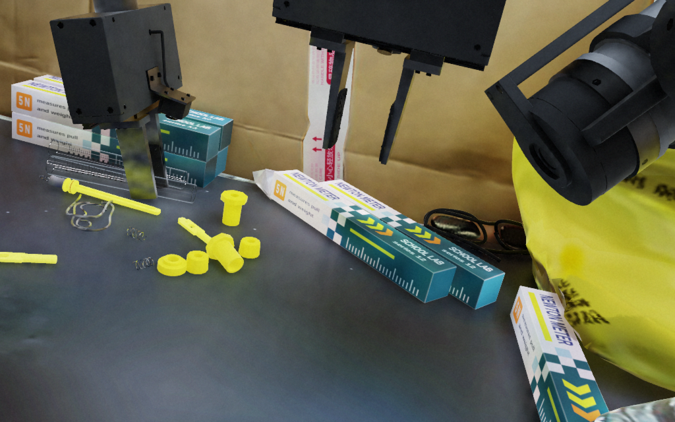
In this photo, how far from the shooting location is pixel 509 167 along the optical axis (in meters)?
0.69

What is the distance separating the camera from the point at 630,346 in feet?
1.55

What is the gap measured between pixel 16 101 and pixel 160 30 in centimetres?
21.0

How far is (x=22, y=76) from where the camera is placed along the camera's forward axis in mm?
741

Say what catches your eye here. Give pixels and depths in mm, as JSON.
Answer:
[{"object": "eyeglasses", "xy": [445, 229], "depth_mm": 676}, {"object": "yellow end plug", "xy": [226, 254], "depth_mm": 521}, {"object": "clear plastic tube", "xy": [83, 169], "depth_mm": 621}]

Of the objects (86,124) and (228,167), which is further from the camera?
(228,167)

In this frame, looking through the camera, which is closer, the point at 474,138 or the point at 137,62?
the point at 137,62

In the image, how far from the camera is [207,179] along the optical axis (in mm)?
680

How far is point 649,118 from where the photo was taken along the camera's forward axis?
319 millimetres

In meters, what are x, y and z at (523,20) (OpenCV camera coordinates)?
(0.182, -0.187, 0.631)

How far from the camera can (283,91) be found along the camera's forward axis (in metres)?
0.70

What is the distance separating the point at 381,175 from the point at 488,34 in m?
0.29

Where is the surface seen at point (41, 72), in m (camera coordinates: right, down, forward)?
(-0.338, -0.158, 0.736)

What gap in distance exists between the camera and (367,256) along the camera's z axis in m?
0.58

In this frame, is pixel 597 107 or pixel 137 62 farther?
pixel 137 62

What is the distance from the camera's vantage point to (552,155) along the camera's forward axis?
13.24 inches

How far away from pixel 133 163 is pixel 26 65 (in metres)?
0.24

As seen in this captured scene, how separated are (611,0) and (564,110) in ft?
0.22
